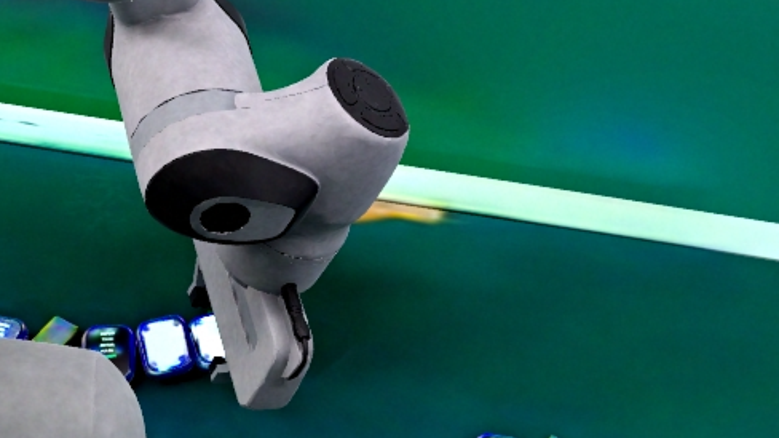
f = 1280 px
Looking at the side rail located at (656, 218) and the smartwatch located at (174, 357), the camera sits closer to the smartwatch.
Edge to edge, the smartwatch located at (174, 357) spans 4.1 centimeters.
